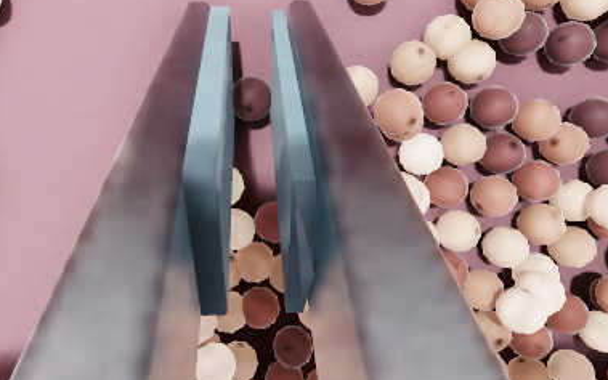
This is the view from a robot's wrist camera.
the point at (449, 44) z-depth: 81 millimeters
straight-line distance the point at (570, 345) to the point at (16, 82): 124 millimeters
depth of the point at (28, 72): 79 millimeters
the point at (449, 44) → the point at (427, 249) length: 59 millimeters
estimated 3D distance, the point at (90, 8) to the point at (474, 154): 76 millimeters
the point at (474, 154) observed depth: 85 millimeters
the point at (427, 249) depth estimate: 33 millimeters
